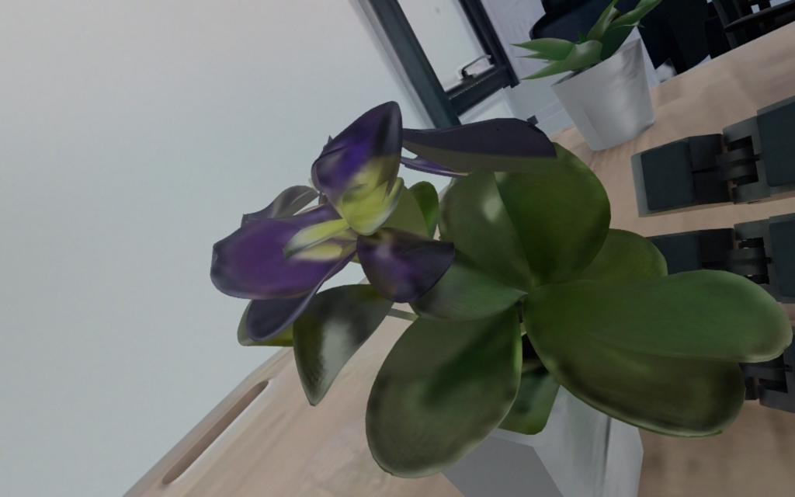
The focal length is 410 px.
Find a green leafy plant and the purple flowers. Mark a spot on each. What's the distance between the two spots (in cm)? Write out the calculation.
Green leafy plant: pixel (595, 109), depth ≈ 47.9 cm
Purple flowers: pixel (550, 327), depth ≈ 7.7 cm
Gap across the image ≈ 27.3 cm
Depth gap = 47.9 - 7.7 = 40.2 cm
Straight-line distance = sqrt(gap across the image^2 + depth gap^2) = sqrt(27.3^2 + 40.2^2) = 48.6 cm
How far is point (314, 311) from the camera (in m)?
0.08
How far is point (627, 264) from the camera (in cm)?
10.5
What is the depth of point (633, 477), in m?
0.13
